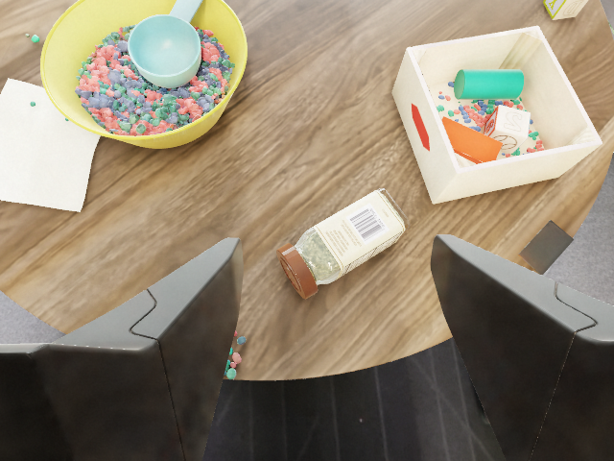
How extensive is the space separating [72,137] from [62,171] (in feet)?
0.12

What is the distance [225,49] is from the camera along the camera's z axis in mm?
403

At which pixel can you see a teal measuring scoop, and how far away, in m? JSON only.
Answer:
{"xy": [158, 49], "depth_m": 0.391}

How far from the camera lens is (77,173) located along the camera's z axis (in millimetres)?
387

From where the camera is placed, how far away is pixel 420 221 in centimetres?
38.6

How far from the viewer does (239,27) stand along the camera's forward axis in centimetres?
37.3

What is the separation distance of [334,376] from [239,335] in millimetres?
1063

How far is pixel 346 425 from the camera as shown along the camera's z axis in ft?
4.20

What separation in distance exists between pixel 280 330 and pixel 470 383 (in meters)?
1.20

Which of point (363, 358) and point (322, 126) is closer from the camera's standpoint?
point (363, 358)

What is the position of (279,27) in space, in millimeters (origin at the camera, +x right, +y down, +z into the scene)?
(-30, -225, 460)

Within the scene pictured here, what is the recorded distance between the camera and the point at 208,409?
83 mm

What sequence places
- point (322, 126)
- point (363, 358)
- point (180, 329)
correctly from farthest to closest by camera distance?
point (322, 126), point (363, 358), point (180, 329)

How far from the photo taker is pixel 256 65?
1.447 ft

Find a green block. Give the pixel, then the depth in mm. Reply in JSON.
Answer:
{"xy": [504, 84], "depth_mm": 404}

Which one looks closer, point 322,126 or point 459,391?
point 322,126

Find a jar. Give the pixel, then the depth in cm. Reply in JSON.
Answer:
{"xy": [363, 221], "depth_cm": 33.7}

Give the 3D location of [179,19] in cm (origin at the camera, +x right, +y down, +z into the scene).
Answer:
(-11.4, -18.9, 37.1)

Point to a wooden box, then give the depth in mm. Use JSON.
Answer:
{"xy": [442, 65], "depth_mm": 406}

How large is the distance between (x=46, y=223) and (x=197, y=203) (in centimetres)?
13.5

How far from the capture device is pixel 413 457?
4.122ft
